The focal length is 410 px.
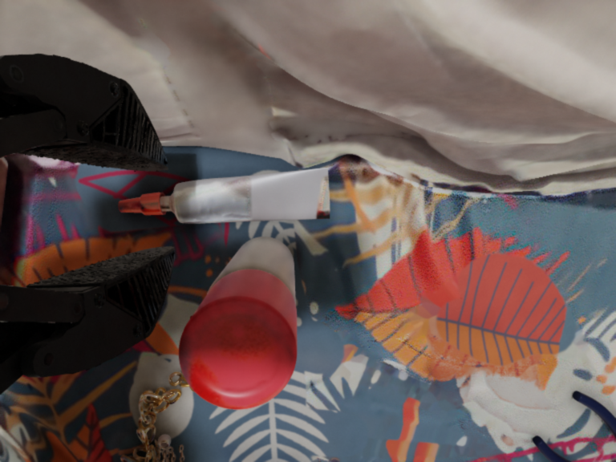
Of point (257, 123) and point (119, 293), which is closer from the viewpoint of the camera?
point (119, 293)

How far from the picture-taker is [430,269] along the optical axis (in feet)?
0.872

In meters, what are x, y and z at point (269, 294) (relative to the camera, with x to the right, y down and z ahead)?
(-0.012, 0.021, 0.134)

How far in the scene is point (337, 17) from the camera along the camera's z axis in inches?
4.53

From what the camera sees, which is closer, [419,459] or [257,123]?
[257,123]

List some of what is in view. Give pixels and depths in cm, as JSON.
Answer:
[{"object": "pliers", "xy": [606, 415], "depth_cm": 27.2}, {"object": "glue tube", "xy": [249, 205], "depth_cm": 24.4}]

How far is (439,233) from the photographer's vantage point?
26.3 cm

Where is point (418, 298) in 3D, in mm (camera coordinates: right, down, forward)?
(72, 44, 268)

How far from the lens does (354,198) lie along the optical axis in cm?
25.9

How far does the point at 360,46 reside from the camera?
12.3 centimetres

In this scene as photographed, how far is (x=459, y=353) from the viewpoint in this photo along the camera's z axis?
273 mm

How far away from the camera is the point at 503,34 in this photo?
0.113m

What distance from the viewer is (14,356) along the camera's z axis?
100 millimetres

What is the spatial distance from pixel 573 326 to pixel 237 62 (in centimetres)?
26.5

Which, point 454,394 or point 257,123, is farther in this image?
point 454,394

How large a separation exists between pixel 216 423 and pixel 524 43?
268mm

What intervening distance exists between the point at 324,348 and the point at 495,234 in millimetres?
133

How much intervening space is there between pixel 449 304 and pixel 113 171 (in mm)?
229
